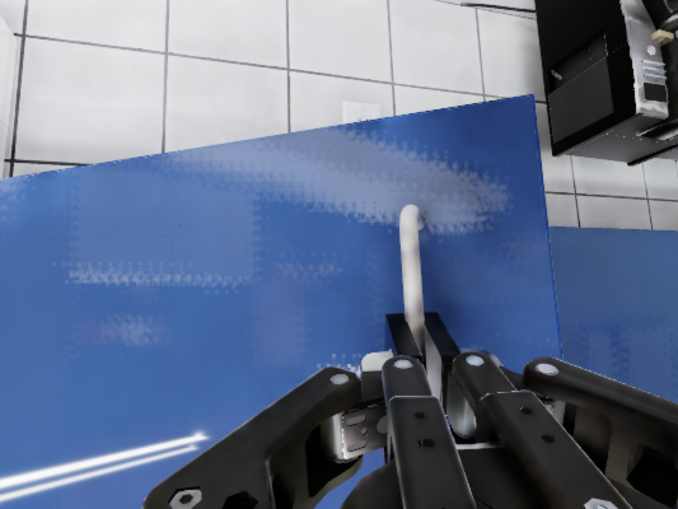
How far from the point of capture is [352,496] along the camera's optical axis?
0.286 ft

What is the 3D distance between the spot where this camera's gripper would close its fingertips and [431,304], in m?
0.022

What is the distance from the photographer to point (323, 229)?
20.5 centimetres

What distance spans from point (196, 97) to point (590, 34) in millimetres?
679

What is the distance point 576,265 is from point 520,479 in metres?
0.428

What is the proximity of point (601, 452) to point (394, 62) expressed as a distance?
868 millimetres

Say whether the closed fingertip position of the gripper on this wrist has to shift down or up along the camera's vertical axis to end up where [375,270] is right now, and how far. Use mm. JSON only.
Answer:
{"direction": "up", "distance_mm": 25}

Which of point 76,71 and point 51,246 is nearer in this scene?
point 51,246

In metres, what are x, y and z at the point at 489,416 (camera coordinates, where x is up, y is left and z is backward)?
(-0.036, -0.034, -0.099)

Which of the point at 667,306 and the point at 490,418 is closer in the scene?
the point at 490,418

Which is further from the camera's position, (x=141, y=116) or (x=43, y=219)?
(x=141, y=116)

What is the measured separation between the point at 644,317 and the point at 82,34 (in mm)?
885

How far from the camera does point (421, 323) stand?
0.157m

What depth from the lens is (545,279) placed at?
174 mm

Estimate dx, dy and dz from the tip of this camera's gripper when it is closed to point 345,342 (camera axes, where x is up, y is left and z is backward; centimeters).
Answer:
(-0.7, 2.4, -2.4)

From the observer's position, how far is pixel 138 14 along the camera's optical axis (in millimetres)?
759

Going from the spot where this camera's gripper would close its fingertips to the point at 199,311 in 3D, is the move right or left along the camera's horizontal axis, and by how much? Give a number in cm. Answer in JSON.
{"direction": "left", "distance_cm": 9.4}

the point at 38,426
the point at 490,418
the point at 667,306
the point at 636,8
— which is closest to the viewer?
the point at 490,418

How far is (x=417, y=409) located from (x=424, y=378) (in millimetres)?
21

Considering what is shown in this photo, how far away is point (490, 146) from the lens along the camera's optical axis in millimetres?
188

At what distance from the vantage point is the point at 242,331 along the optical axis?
0.210m

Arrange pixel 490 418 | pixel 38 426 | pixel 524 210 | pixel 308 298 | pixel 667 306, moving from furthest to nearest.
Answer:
pixel 667 306, pixel 38 426, pixel 308 298, pixel 524 210, pixel 490 418

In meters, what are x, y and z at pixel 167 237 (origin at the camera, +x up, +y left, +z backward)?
(0.009, 0.086, -0.230)

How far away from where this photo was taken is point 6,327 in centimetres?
25.3

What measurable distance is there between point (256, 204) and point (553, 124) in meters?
0.783

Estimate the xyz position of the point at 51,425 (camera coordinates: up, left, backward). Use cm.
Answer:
(-8.7, 14.5, -23.5)

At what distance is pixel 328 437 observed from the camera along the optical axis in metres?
0.117
